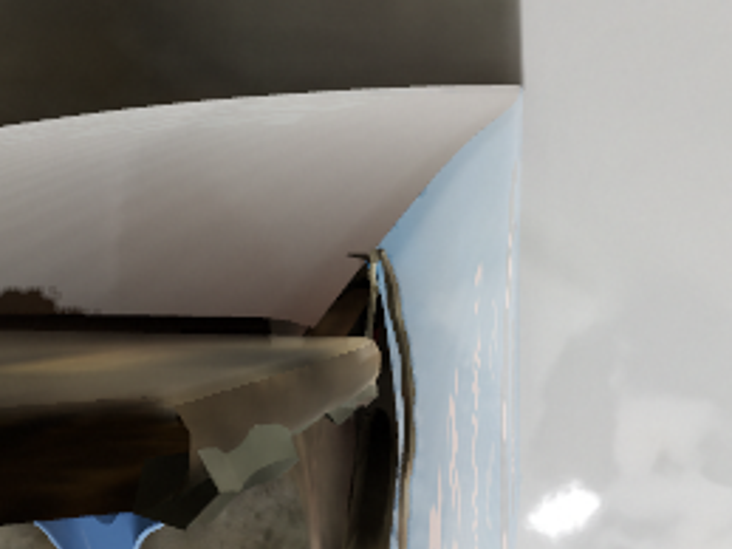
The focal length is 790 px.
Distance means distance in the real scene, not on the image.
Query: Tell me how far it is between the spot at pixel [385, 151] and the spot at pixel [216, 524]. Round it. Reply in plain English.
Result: Around 0.18m, point to point.
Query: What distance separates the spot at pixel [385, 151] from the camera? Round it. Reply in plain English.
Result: 0.09m.
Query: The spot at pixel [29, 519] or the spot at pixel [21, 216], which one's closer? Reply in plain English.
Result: Closer: the spot at pixel [29, 519]
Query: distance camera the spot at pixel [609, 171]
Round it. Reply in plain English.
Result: It's roughly 0.27m from the lens.
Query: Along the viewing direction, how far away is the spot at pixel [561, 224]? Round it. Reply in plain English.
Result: I'd estimate 0.28m.
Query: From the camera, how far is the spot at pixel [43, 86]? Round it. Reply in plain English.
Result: 0.31m from the camera.
